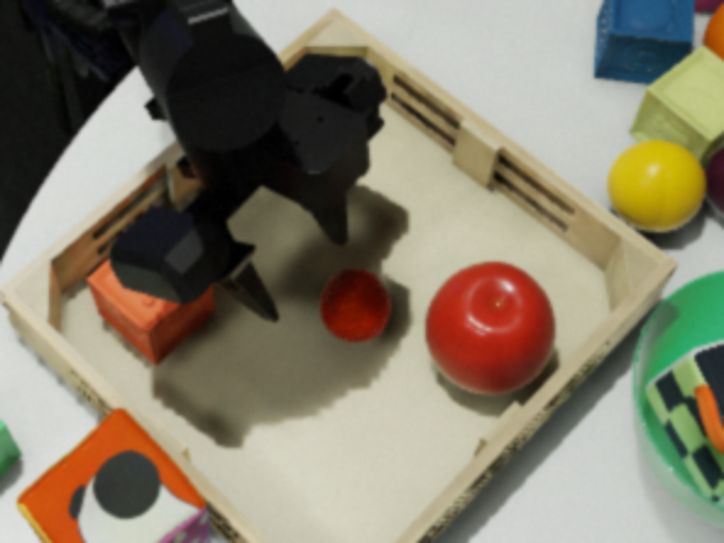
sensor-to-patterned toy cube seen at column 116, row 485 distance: 0.706 metres
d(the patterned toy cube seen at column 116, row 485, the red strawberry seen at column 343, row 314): 0.177 metres
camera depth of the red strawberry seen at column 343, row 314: 0.799 metres
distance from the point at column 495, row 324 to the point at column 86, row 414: 0.256 metres
